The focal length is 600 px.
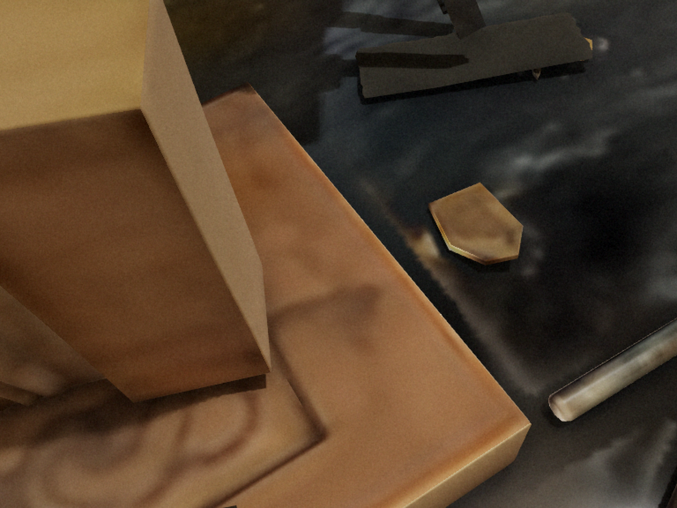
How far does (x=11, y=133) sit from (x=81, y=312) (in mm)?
53

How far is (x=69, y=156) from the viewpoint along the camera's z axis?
0.298ft

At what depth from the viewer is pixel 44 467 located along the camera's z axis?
0.16 meters

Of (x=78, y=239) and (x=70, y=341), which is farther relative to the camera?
(x=70, y=341)

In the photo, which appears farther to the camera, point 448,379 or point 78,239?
point 448,379

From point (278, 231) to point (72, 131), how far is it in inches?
4.49

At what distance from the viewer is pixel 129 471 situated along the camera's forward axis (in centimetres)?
16.0

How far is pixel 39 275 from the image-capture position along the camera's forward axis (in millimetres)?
115

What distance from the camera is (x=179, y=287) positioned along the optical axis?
0.13 metres

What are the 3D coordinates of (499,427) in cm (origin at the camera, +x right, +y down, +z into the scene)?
(4.2, 4.5, 15.5)

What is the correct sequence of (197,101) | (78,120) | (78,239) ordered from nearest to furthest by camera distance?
1. (78,120)
2. (78,239)
3. (197,101)

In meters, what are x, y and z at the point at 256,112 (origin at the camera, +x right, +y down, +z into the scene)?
(-0.032, -0.056, 0.234)

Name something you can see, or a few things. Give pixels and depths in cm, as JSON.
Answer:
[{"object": "thin metal rod", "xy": [569, 408], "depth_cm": 18.1}, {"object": "largest wood chip", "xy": [456, 218], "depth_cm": 23.0}]

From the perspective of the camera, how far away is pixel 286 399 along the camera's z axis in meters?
0.17

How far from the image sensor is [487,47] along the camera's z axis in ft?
0.93

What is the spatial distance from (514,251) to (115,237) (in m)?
0.15

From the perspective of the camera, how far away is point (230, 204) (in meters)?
0.15

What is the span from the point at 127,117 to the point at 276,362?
105 millimetres
